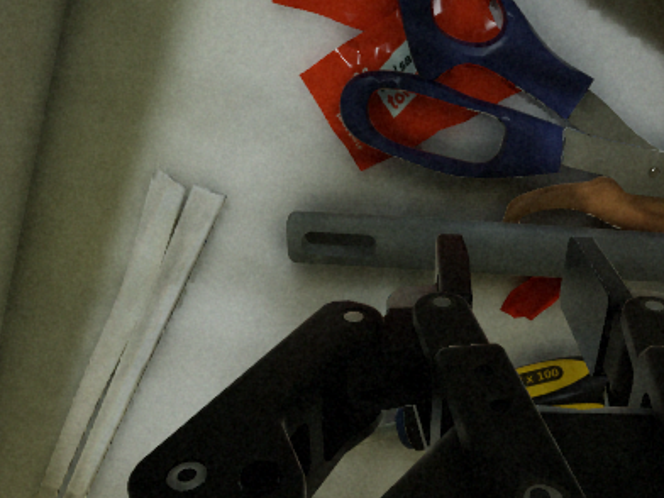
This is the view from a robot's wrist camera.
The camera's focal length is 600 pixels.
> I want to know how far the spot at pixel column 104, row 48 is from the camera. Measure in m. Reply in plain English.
Estimated at 0.223 metres.
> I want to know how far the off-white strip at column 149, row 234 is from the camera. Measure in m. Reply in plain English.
Estimated at 0.248 metres.
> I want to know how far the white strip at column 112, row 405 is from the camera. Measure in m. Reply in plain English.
Estimated at 0.290 metres.
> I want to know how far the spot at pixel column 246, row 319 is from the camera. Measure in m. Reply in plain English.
Estimated at 0.265 metres.
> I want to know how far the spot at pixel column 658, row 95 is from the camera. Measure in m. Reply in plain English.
Estimated at 0.203 metres.
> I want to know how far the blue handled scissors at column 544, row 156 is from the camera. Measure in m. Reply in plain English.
Estimated at 0.203 metres.
